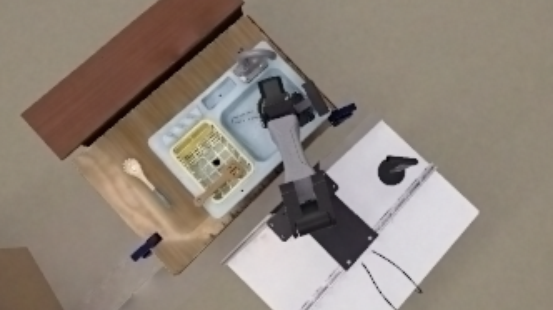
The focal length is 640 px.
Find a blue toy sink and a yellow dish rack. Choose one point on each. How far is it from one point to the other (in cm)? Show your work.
Blue toy sink: at (229, 89), depth ≈ 168.2 cm
Yellow dish rack: at (184, 142), depth ≈ 159.7 cm
Offset across the image ≈ 16.1 cm
Depth offset = 168.2 − 159.7 = 8.5 cm
Total distance = √(offset across the image² + depth offset²) = √(16.1² + 8.5²) = 18.2 cm
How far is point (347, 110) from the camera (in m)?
1.72
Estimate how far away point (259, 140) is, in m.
1.68
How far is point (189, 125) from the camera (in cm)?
160.1
